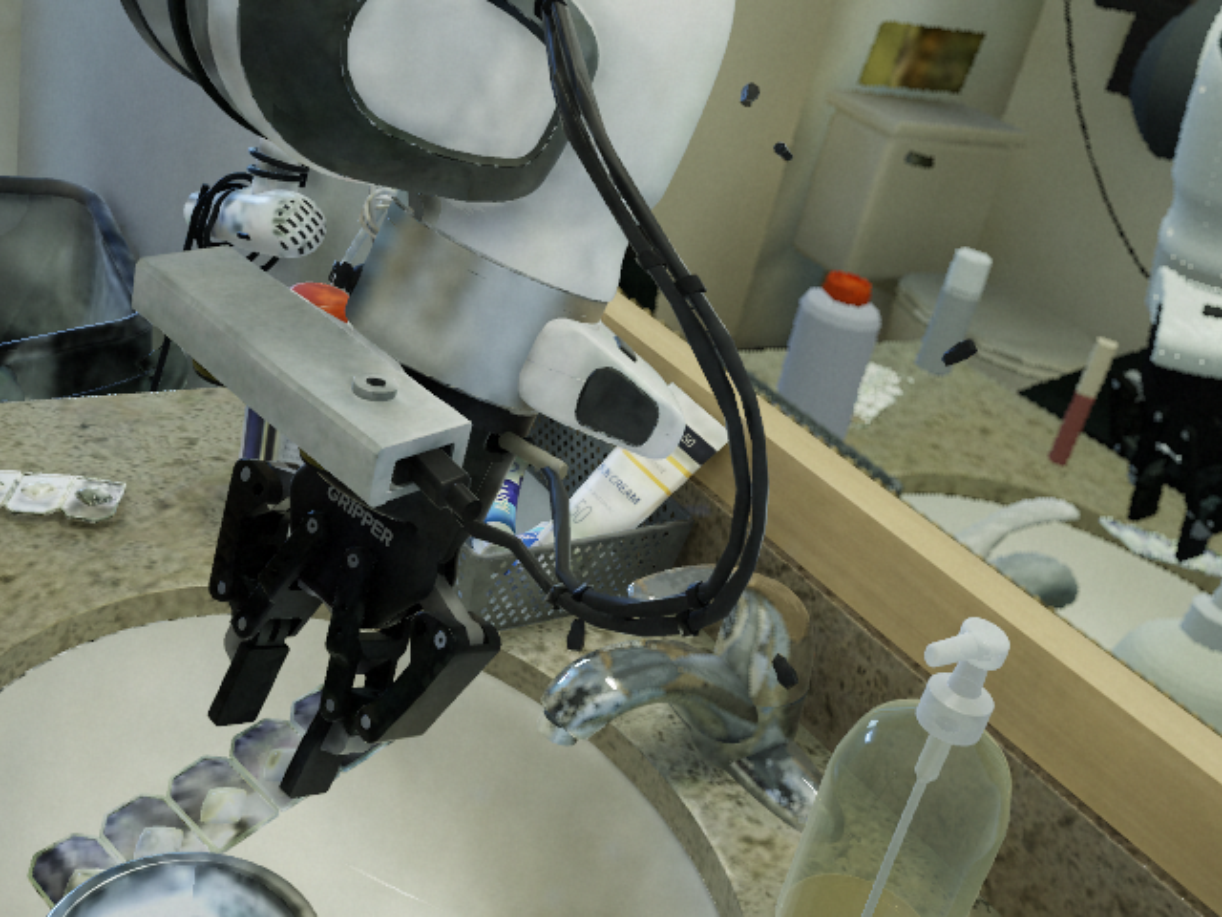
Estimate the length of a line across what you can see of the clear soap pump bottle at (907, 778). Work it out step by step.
Physical span ~ 7.6 cm
Opposite edges: (834, 751), (1009, 815)
Span in pixels = sqrt((1009 - 834)**2 + (815 - 751)**2) = 186 px
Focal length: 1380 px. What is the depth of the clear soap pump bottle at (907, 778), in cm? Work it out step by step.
Distance from the camera = focal length * physical span / span in pixels = 1380 * 7.6 / 186 = 56.4 cm
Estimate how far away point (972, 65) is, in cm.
65.3
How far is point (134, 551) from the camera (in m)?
0.758
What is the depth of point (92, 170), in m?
1.691
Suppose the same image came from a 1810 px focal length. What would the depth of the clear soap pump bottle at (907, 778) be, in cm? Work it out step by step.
Distance from the camera = focal length * physical span / span in pixels = 1810 * 7.6 / 186 = 74.0 cm
